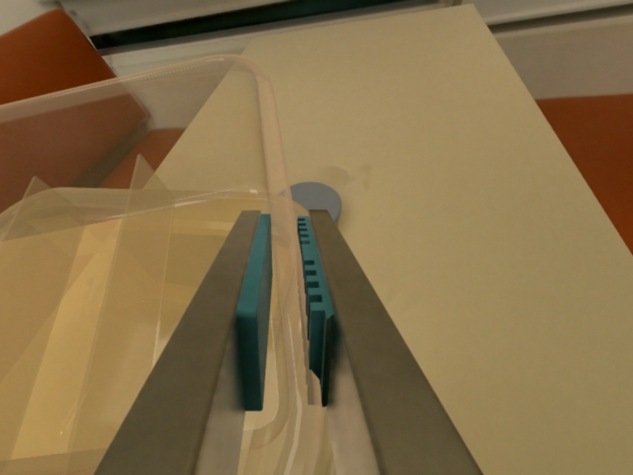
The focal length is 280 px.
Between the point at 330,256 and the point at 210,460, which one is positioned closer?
the point at 210,460

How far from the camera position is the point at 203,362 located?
0.029 m

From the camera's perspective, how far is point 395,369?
3.0 cm

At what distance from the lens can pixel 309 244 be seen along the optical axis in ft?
0.206

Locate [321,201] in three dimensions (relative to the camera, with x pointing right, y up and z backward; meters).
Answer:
(0.006, 0.043, -0.340)

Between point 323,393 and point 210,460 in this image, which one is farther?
point 323,393

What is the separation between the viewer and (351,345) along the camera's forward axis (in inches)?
1.30

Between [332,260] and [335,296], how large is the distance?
0.012m

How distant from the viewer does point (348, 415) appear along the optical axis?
32 mm

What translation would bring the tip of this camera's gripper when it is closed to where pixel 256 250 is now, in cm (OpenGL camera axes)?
(-0.3, 0.0, 2.9)

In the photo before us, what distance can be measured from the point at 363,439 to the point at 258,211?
0.209ft

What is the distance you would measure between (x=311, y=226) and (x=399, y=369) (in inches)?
1.87

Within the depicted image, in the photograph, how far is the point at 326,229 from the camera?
68 millimetres

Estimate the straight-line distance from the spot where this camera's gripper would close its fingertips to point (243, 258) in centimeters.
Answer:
3.4

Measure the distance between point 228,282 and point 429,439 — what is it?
0.105 ft

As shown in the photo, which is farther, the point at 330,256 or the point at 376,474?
the point at 330,256

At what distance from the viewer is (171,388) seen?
0.026 metres

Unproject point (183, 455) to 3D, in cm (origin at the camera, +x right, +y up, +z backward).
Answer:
(-1.0, -1.7, -2.1)

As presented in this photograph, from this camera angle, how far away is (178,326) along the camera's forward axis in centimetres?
3.4

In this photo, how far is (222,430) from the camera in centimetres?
2.9

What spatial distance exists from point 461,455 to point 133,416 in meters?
0.027

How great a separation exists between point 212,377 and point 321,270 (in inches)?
1.11

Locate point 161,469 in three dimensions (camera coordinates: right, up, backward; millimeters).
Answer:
(-12, -18, -20)
